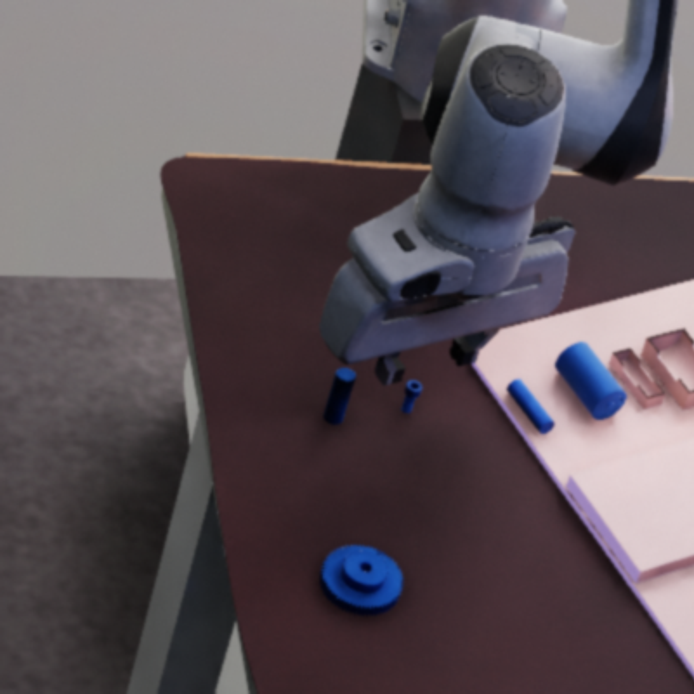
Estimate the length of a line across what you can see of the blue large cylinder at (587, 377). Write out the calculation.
Actual span ≈ 6.6 cm
Edge pixels: (566, 349), (615, 413)
Span in the image = √((615 - 566)² + (413 - 349)²) = 81 px
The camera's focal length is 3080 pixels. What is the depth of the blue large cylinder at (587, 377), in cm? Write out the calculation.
Depth = focal length × actual span / span in the image = 3080 × 6.6 / 81 = 251.0 cm
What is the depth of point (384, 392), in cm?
244.3
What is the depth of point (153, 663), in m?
2.590
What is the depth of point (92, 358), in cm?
356.5
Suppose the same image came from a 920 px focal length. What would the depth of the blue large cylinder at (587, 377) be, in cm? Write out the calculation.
Depth = focal length × actual span / span in the image = 920 × 6.6 / 81 = 75.0 cm
